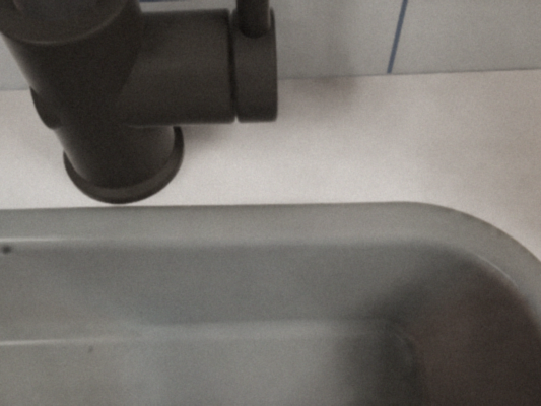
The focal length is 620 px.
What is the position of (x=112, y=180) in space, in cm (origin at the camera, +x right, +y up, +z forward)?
(-4.5, 0.6, 17.5)

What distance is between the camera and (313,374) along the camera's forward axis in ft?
0.73

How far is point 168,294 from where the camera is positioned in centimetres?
20.4

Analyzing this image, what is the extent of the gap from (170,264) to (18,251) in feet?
0.14

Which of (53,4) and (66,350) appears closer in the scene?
(53,4)

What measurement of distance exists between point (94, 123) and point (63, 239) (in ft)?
0.13

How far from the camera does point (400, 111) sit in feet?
0.65

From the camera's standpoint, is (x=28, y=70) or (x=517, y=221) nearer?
(x=28, y=70)

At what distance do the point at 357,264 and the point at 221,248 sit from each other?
4.1cm

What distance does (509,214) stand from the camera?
0.591 feet

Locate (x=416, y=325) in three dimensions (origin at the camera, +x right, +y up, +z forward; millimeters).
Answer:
(51, -43, 218)

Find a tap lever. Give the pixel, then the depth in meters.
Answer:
(251, 79), 0.146 meters

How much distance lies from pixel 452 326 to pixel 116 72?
129 mm

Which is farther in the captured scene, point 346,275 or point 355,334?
point 355,334

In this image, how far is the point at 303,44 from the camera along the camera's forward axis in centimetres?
19.1

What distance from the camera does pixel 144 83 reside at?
5.74 inches

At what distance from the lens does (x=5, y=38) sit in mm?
130

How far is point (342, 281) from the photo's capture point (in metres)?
0.20
